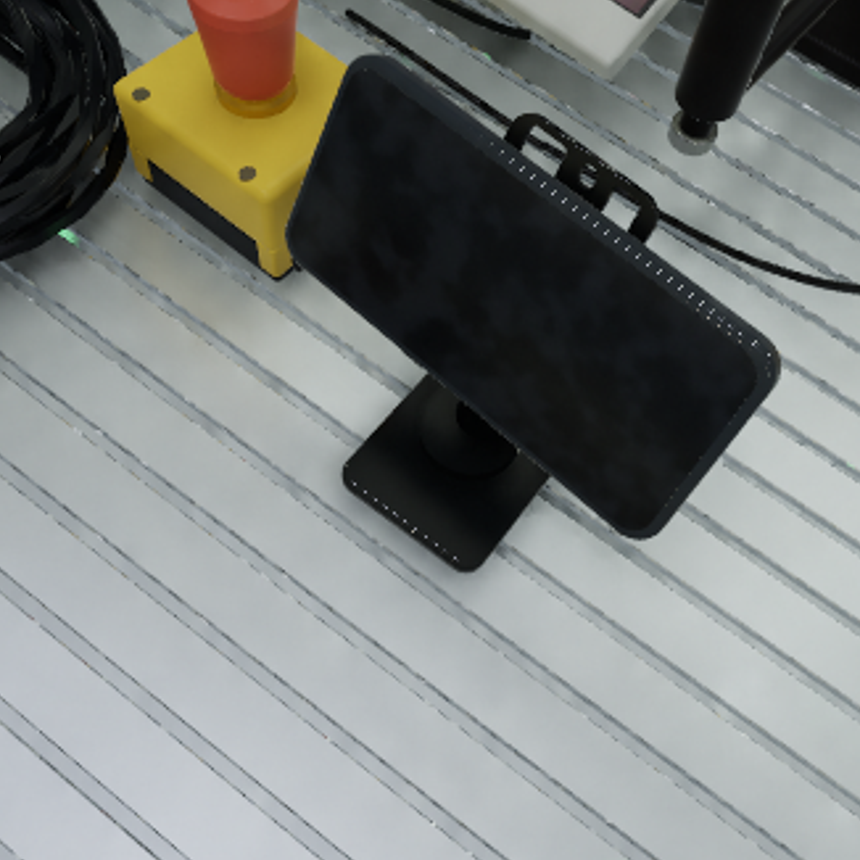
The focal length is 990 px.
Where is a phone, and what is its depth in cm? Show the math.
Position in the image: (513, 325)
Opposite edges: (314, 151), (721, 456)
Apparent size = sqrt((721 - 314)^2 + (456 - 151)^2) = 509 px
Actual size: about 14.8 cm
Distance = focal length * actual size / apparent size = 990 * 14.8 / 509 = 28.8 cm
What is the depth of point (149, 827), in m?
0.28
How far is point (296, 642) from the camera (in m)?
0.31
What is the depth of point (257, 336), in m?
0.36
